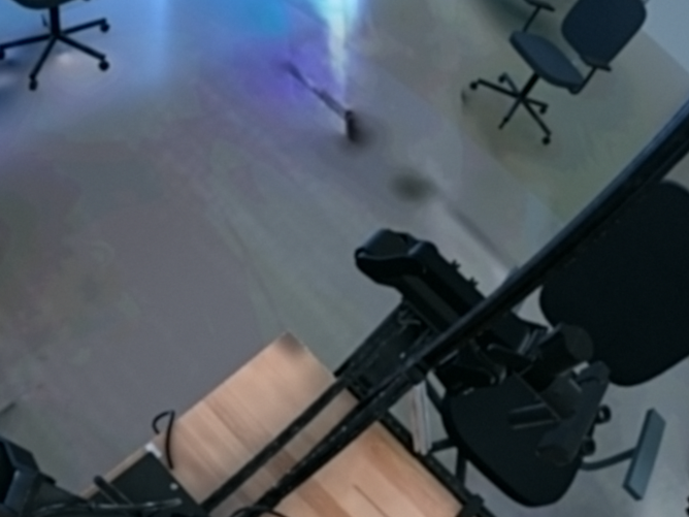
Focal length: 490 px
Question: Determine the additional camera distance of pixel [383, 511] over pixel [607, 208]. I need it in millimeters. Just the number.
Answer: 368

Question: From this vantage point, how far off is pixel [506, 439], in millimeters? Just the number.
Answer: 1173

Question: Determine the distance from pixel [506, 439] to pixel [573, 281]. I need it in millimeters. Just the number.
Answer: 451

Question: Can you estimate how far pixel [440, 377] is from pixel [607, 208], in millimeters? Just the number.
Answer: 558

Question: What margin of depth does pixel [573, 281] have over pixel [476, 290], in millimeters? Just the number.
Answer: 488

